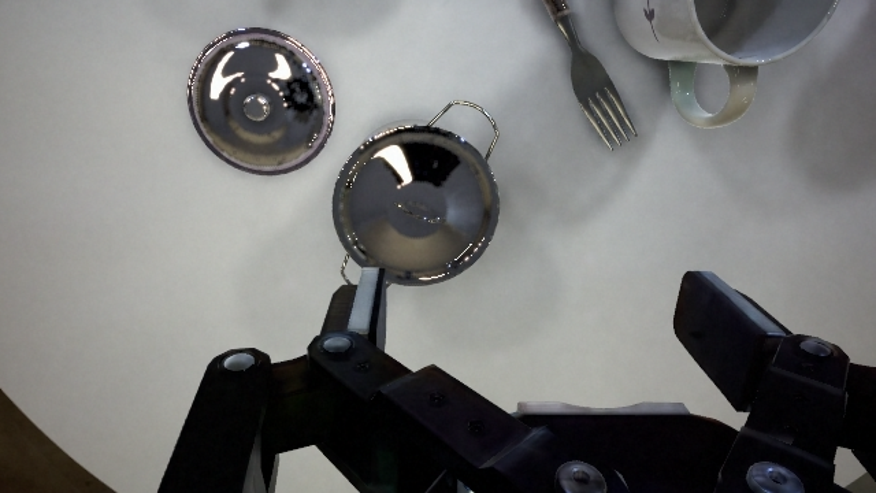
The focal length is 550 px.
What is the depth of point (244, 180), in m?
0.378
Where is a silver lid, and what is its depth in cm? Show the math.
Location: (232, 107)
Opposite edges: (187, 101), (335, 101)
Size in pixels = 335 − 187 = 148 px
Real size ≈ 9.5 cm
Distance from the camera = focal length × real size / size in pixels = 550 × 9.5 / 148 = 35.3 cm
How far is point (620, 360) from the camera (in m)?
0.455
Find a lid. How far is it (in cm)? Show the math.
Location: (411, 208)
Opposite edges: (331, 205), (499, 205)
Size in pixels = 499 − 331 = 168 px
Real size ≈ 10.0 cm
Distance from the camera = focal length × real size / size in pixels = 550 × 10.0 / 168 = 32.7 cm
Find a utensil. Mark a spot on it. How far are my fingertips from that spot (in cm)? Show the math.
Where the fingertips would meet: pixel (524, 278), depth ≈ 17.1 cm
Utensil: pixel (594, 82), depth ≈ 37.1 cm
Forward = object depth − fingertip depth = 37.1 − 17.1 = 20.0 cm
Right of the fingertips ≈ 7.9 cm
Down from the fingertips ≈ -12.1 cm
Straight-line distance = √(forward² + right² + down²) = √(20.0² + 7.9² + (-12.1)²) = 24.7 cm
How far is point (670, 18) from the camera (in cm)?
29.0
